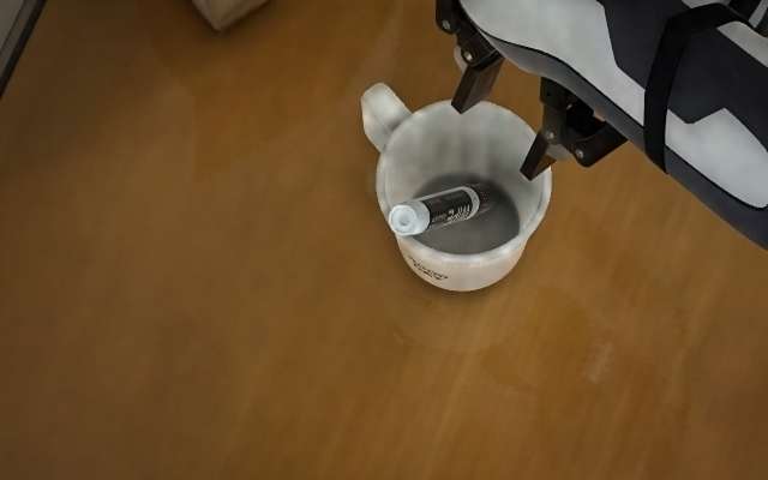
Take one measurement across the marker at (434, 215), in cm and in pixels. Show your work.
Real size ≈ 1.8 cm
Edges: (429, 195), (438, 227)
Size in pixels = sqrt((438 - 429)^2 + (227 - 195)^2) = 33 px
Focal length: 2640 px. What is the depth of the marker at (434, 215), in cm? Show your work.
Depth = focal length * real size / size in pixels = 2640 * 1.8 / 33 = 144.0 cm
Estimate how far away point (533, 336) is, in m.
1.503
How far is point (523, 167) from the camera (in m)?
1.328
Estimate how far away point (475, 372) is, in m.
1.497
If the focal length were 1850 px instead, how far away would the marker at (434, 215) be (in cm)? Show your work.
Depth = focal length * real size / size in pixels = 1850 * 1.8 / 33 = 100.9 cm
